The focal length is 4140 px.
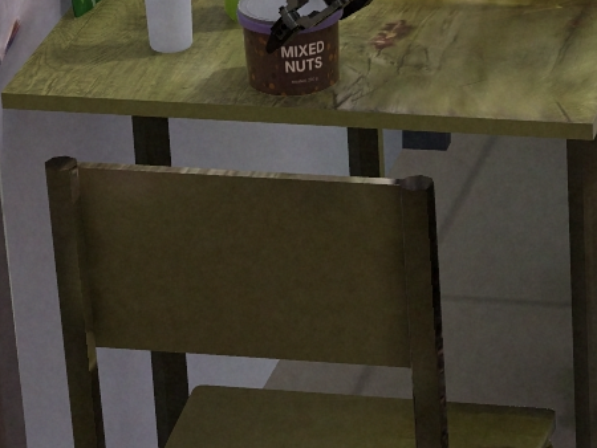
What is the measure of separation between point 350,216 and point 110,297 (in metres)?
0.243

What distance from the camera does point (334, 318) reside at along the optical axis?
3597 millimetres

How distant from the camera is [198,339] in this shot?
3.642 m

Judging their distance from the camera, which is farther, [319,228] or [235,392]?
[235,392]

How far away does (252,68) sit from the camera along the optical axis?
157.74 inches

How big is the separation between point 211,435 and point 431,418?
48.0 centimetres

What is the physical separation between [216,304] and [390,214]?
0.189 metres

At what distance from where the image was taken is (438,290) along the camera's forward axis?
11.666 ft

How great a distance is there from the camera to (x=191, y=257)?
3605 millimetres

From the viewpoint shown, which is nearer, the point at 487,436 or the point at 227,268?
the point at 227,268

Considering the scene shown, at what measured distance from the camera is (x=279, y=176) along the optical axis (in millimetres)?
3550

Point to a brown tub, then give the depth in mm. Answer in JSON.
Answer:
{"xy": [316, 74], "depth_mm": 3993}

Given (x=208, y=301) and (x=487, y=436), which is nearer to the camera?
(x=208, y=301)

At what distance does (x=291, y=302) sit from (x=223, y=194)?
0.379 ft

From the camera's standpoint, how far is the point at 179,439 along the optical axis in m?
4.034

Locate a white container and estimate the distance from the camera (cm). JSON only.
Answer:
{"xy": [166, 29], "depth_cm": 410.6}

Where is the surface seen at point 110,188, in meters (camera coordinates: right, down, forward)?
(-0.163, -0.030, 3.594)

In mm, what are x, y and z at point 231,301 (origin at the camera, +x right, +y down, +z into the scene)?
(-58, 68, 3616)

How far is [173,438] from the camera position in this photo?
4.037m
